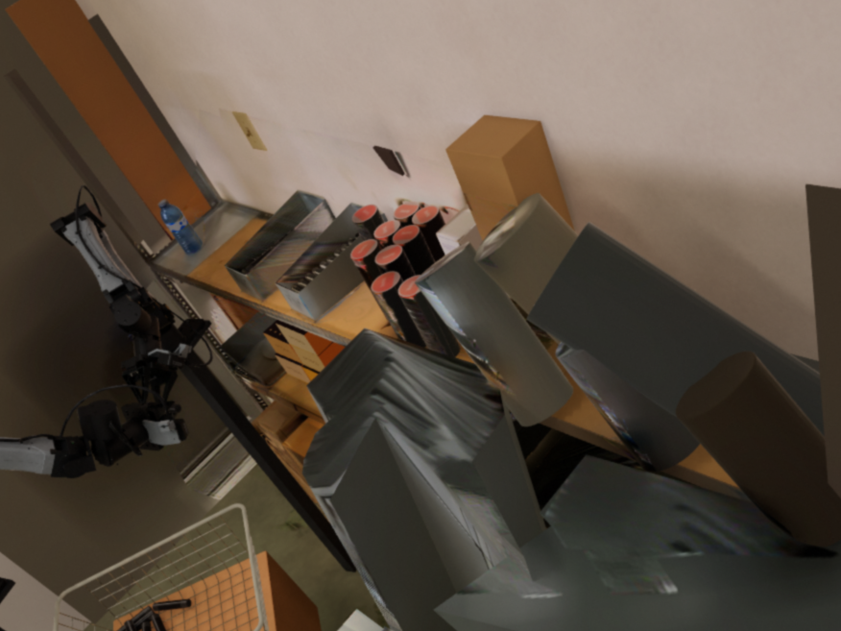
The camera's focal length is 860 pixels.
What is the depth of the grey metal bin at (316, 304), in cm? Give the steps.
Physical size ≈ 15.6 cm
Opposite edges: (312, 243), (357, 286)
Size in the image = √((357 - 312)² + (286 - 243)²) = 62 px
Distance from the camera = focal length × physical size / size in the image = 860 × 15.6 / 62 = 216.4 cm
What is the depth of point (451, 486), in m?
1.461
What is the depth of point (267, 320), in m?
2.974
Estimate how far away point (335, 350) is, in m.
2.566
